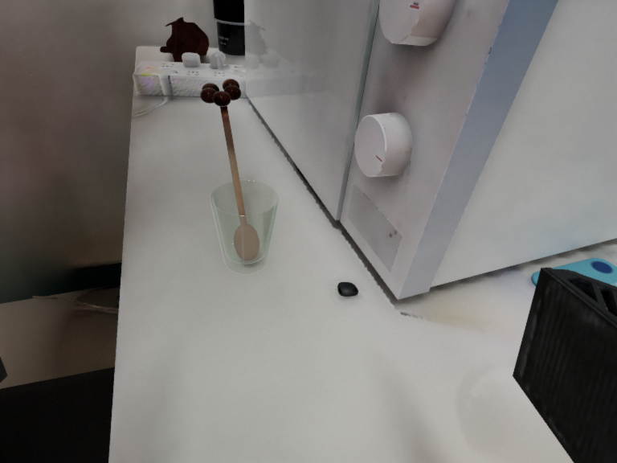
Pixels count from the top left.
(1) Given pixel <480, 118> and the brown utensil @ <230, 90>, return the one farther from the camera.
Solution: The brown utensil @ <230, 90>
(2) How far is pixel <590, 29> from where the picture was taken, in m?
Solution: 0.165 meters
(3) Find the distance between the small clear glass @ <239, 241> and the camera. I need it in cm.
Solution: 24.3 centimeters
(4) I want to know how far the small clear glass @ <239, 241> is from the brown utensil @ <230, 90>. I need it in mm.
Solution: 106 millimeters
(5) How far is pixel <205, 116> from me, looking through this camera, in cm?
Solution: 51.5 centimeters
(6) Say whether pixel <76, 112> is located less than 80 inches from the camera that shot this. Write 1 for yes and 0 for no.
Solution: 1
